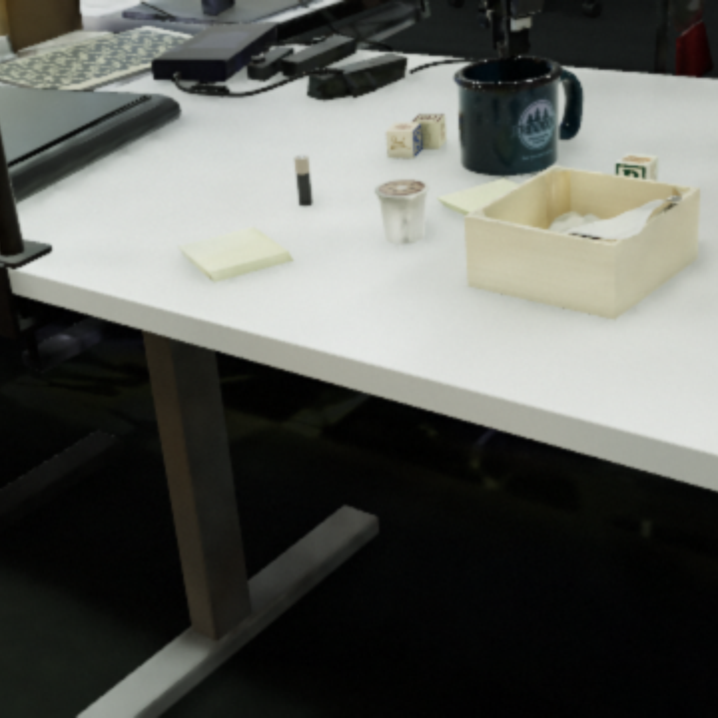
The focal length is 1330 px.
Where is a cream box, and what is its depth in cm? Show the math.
Position in the image: (581, 270)
Opposite edges: (465, 224), (695, 259)
Size in the image = sqrt((695 - 465)**2 + (259 - 224)**2) = 233 px
Physical size ~ 18.8 cm
Depth = focal length * physical size / size in the image = 1330 * 18.8 / 233 = 107.3 cm
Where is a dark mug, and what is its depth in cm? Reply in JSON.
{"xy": [525, 88], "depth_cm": 124.9}
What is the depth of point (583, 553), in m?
2.025
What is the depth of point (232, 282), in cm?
114.2
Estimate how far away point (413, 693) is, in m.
1.791
